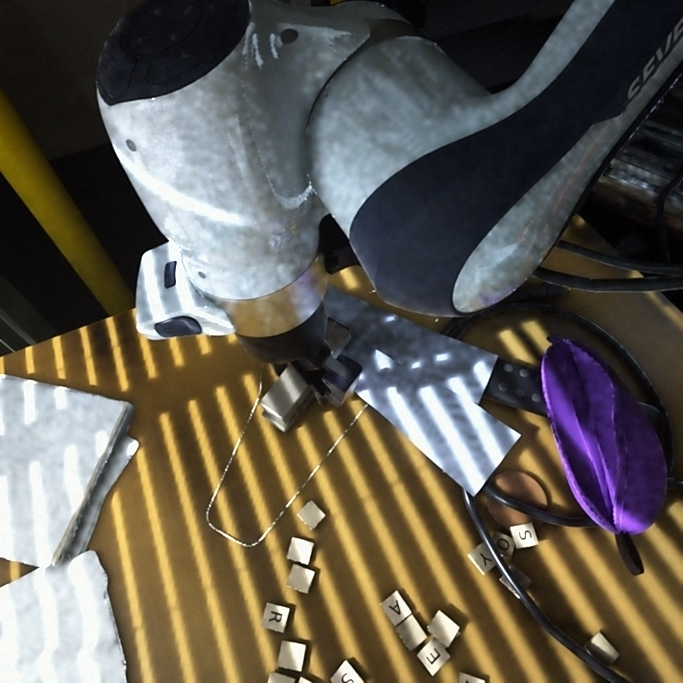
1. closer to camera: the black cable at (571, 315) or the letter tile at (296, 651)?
letter tile
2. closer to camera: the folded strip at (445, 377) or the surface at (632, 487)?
surface at (632, 487)
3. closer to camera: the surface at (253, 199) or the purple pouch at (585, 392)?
surface at (253, 199)
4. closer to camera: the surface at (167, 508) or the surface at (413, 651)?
surface at (413, 651)
